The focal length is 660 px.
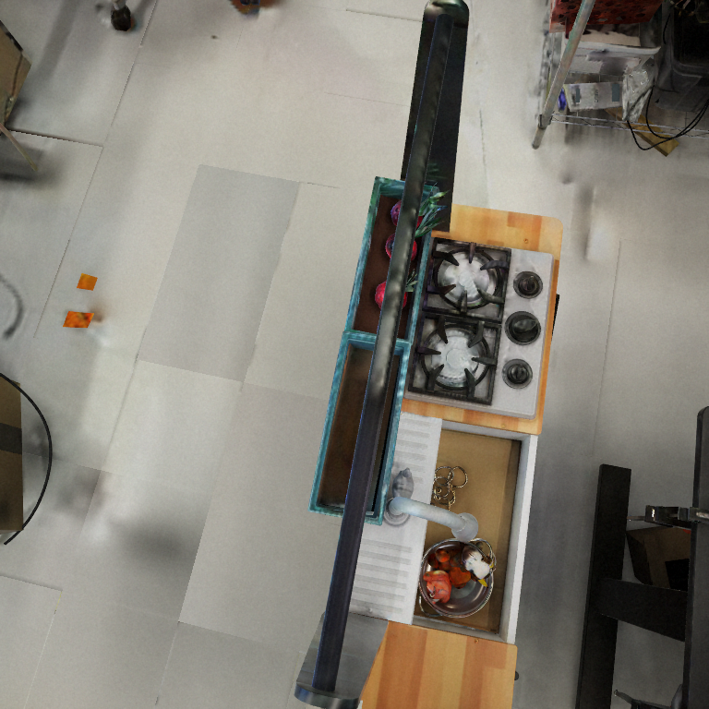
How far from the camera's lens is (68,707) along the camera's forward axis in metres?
1.537

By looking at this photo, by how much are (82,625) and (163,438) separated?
47.8cm

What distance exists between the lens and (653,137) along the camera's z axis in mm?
1838

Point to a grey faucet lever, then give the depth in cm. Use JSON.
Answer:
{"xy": [404, 486], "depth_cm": 100.7}

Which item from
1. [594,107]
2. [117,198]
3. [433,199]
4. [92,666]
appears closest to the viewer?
[433,199]

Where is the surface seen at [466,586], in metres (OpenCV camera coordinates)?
(0.190, 0.392, 1.112)

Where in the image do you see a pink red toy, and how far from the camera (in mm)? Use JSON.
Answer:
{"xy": [437, 592], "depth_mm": 1051}

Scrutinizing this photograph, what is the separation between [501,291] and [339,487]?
1.474 ft

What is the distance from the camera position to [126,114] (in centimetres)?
196.6

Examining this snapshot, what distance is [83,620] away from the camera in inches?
62.48

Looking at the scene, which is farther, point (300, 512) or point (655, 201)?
point (655, 201)

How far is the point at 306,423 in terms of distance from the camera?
1688 millimetres

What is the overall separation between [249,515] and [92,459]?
43.7cm

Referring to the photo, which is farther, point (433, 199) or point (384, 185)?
point (384, 185)

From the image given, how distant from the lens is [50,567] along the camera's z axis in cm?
162.5

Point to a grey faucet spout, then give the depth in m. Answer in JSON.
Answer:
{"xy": [458, 522], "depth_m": 0.857}

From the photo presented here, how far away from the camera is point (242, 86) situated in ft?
6.469

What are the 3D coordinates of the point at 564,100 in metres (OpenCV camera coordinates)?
(0.551, -0.667, 1.726)

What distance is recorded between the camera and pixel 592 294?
1.742 metres

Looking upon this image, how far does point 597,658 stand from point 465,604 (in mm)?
573

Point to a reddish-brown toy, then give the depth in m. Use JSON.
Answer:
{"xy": [454, 573], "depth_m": 1.083}
